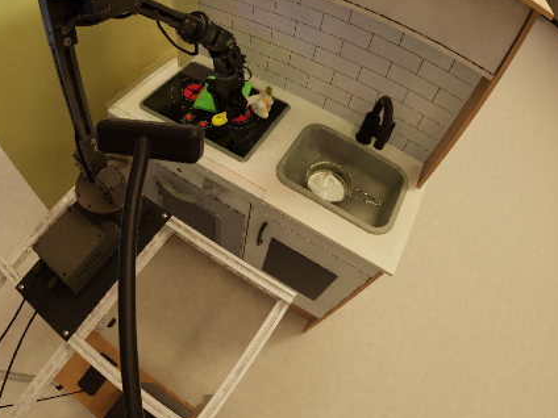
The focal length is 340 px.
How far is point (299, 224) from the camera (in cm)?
60.6
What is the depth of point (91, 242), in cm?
47.6
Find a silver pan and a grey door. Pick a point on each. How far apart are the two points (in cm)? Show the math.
Silver pan: at (328, 184), depth ≈ 69.9 cm
Grey door: at (273, 247), depth ≈ 73.5 cm
Gap in the image plane ≈ 17.6 cm
Depth gap = 73.5 − 69.9 = 3.6 cm
Distance = √(gap in the image plane² + depth gap²) = √(17.6² + 3.6²) = 18.0 cm
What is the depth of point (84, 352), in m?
0.453
